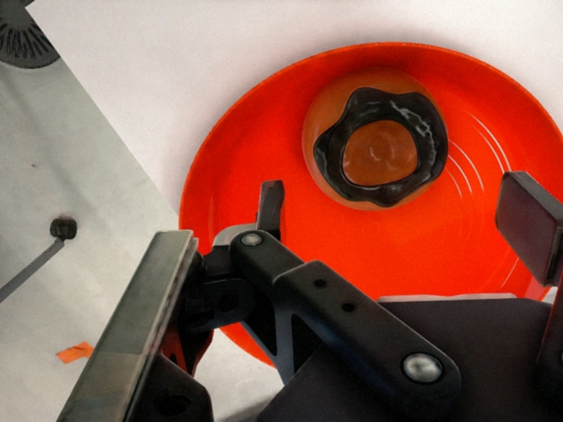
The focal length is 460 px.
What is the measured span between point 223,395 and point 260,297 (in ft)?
4.918

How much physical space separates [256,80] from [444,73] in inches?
3.13

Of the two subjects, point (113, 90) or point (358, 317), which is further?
point (113, 90)

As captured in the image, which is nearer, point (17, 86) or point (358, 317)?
point (358, 317)

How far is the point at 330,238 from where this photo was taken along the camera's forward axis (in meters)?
0.231

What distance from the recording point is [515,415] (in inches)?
2.77

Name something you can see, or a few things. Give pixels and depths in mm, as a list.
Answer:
- donut (383,114): 175 mm

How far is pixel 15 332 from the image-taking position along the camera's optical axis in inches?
54.50

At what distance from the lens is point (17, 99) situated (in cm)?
104.6

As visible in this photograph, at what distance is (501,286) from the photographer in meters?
0.240

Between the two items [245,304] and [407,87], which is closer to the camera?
[245,304]

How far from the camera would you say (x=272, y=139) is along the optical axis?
208 millimetres

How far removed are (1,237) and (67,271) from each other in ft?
0.600

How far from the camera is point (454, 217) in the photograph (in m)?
0.224

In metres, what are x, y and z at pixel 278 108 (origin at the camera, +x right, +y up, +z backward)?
(-0.001, 0.045, -0.201)

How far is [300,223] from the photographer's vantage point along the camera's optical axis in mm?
228

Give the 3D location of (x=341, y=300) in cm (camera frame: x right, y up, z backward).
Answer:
(1.2, -1.7, -8.7)

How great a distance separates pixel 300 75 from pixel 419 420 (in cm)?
14.7
